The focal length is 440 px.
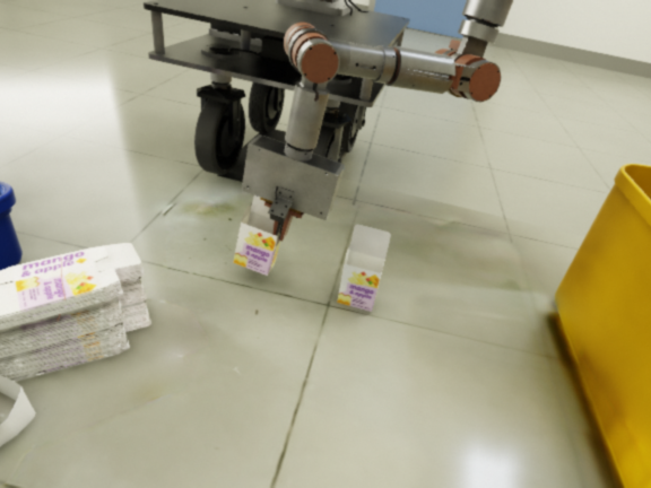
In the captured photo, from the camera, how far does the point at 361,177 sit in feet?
4.053

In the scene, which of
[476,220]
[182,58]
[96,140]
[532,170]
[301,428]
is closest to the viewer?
[301,428]

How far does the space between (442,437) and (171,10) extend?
2.870ft

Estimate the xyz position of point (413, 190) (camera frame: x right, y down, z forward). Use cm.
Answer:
(24.3, -14.8, 121.4)

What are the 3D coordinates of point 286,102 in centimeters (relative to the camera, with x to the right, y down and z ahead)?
(-14.3, -52.9, 166.7)

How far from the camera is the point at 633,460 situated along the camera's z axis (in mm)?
561

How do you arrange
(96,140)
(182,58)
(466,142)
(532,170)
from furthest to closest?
1. (466,142)
2. (532,170)
3. (96,140)
4. (182,58)

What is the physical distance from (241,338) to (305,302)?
0.138 metres

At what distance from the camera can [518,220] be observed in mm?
1148

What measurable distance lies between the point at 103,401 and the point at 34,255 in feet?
1.190

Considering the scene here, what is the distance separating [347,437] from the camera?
59.7 cm

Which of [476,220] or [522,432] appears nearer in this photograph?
[522,432]

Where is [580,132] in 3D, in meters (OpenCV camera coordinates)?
(1.098, -0.479, 1.855)

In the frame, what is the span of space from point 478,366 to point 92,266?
23.95 inches

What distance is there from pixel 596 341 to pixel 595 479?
210 mm

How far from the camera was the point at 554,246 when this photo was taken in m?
1.064

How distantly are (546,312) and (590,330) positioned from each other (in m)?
0.139

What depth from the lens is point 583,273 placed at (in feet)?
2.544

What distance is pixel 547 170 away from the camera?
1463mm

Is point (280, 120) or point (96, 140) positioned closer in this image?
point (96, 140)

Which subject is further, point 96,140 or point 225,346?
point 96,140

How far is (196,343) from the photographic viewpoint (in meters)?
0.699

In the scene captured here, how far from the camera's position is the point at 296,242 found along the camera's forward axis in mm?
949
